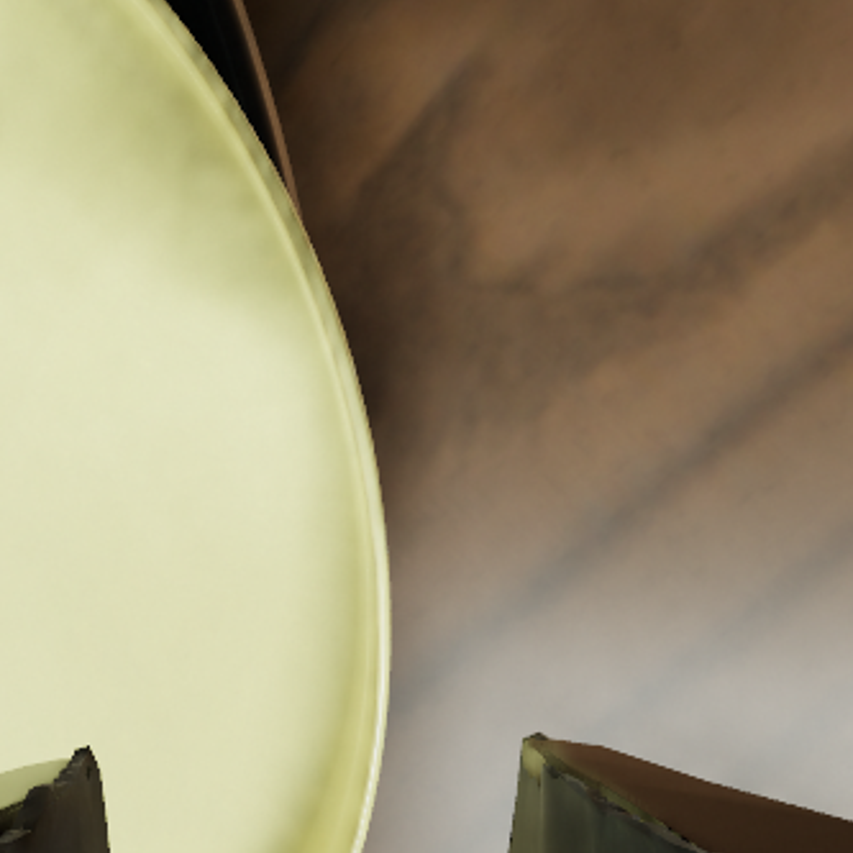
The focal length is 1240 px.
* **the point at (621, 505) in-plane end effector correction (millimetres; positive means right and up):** [40, 3]
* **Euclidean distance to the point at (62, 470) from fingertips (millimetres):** 78
